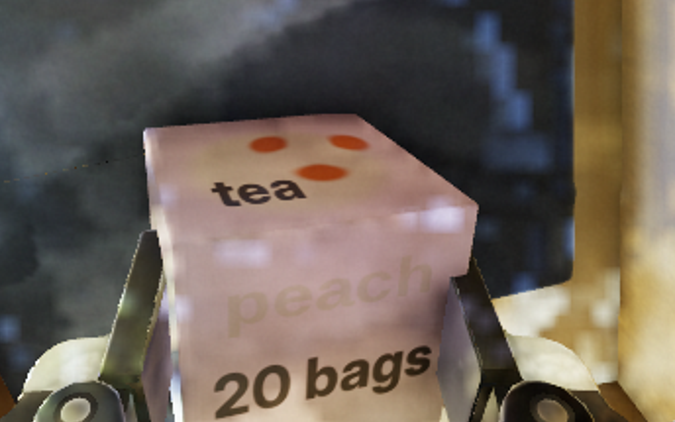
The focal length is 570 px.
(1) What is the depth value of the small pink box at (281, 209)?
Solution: 9.6 cm
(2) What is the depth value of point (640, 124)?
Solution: 17.8 cm
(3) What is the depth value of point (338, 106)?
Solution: 14.3 cm
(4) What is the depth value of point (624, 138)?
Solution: 18.9 cm
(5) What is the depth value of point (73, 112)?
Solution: 13.6 cm
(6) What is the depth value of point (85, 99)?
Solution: 13.5 cm
